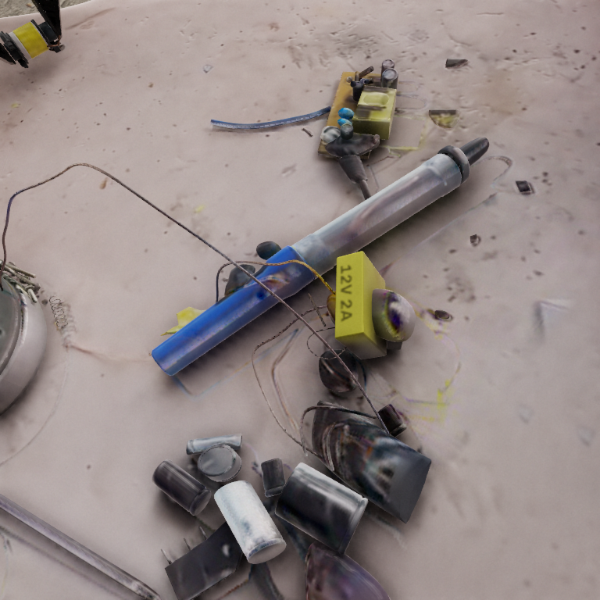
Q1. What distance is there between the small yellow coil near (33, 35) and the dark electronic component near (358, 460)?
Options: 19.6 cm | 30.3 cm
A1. 30.3 cm

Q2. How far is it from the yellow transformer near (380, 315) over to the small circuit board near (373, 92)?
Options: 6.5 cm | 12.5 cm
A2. 12.5 cm

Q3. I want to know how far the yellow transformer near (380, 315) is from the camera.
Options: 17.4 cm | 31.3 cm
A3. 17.4 cm

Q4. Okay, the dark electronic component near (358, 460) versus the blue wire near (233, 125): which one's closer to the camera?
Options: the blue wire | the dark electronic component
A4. the dark electronic component

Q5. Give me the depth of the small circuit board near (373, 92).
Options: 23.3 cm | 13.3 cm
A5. 23.3 cm

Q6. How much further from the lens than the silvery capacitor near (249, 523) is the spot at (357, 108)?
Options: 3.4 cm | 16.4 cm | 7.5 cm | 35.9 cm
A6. 7.5 cm

